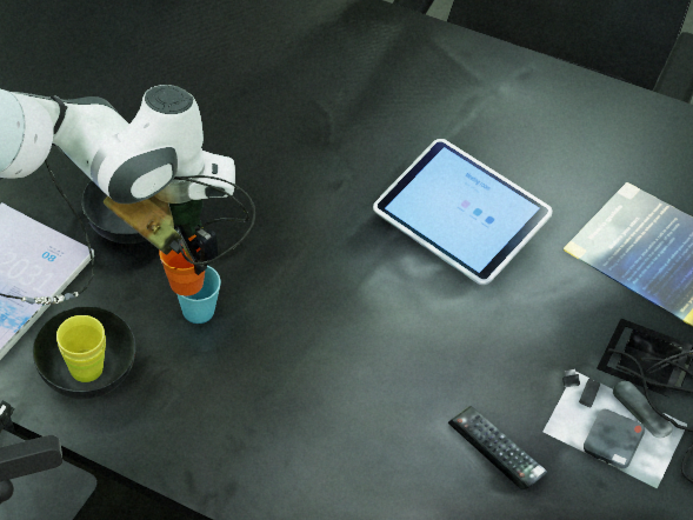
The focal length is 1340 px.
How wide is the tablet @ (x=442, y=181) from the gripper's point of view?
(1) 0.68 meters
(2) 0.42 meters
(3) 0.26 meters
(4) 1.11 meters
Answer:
(3)
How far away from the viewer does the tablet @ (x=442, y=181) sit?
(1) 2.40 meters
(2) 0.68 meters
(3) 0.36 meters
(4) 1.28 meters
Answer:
(1)
